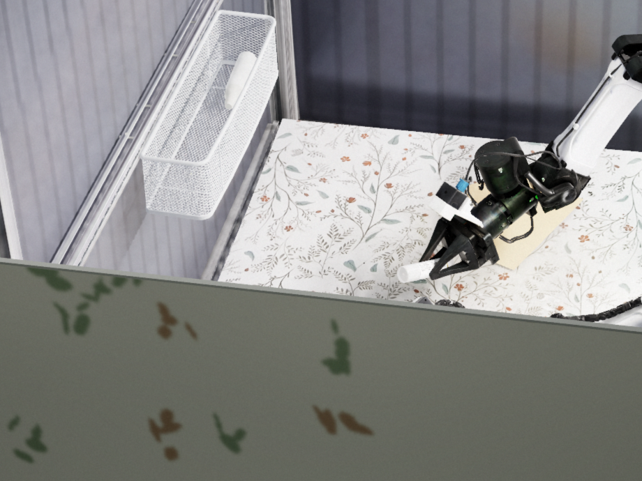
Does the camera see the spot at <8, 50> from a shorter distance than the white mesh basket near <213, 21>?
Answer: yes
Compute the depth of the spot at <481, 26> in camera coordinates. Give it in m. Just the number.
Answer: 3.4
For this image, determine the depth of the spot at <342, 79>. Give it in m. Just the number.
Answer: 3.6
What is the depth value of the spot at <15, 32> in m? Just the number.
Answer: 2.3
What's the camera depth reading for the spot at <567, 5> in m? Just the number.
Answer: 3.4
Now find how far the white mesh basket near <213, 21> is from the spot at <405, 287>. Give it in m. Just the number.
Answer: 0.5
